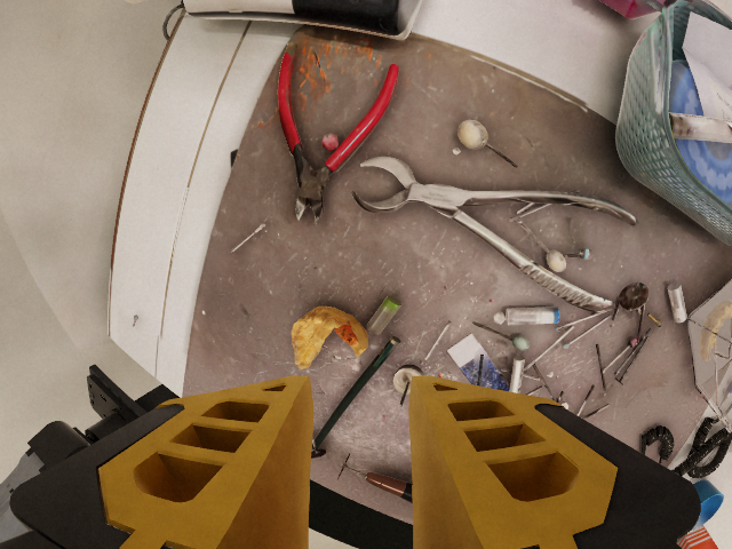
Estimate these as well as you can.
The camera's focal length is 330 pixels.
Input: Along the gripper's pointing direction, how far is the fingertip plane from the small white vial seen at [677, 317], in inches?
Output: 3 inches
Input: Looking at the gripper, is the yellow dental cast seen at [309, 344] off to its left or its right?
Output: Left
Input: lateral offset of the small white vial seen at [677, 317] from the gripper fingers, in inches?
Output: Right by 9 inches
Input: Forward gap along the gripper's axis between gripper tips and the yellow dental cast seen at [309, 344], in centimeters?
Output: 14 centimeters
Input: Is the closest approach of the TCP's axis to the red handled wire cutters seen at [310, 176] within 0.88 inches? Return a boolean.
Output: False
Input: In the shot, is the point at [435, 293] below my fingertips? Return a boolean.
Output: False
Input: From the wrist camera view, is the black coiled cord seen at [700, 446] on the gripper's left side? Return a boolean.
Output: False
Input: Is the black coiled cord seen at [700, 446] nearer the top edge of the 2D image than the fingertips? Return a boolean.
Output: False
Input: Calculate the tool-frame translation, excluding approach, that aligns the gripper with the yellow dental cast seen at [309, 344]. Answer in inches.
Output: Left by 2 inches, then down by 3 inches
